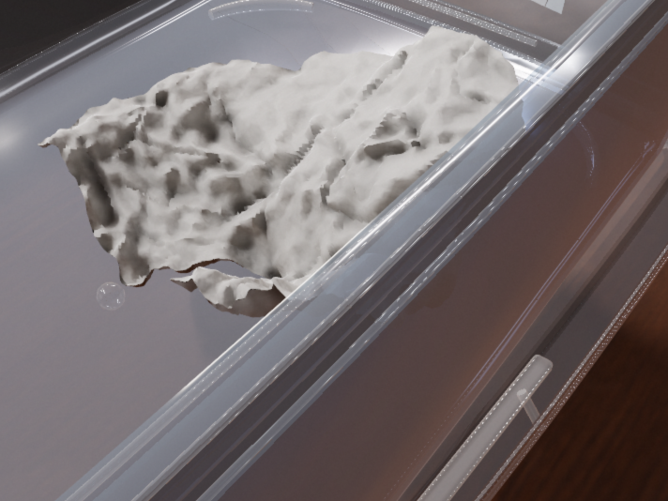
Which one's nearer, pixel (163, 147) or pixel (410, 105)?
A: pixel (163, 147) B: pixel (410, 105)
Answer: B
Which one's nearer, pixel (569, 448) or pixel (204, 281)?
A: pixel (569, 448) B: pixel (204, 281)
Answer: B
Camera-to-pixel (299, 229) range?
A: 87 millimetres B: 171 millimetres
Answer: B
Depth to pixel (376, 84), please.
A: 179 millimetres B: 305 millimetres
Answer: A
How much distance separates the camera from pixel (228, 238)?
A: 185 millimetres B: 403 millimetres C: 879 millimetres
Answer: A
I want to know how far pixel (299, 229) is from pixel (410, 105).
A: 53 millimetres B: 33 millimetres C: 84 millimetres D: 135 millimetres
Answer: B
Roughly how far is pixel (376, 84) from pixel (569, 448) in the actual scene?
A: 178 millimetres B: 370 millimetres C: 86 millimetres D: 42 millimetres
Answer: C
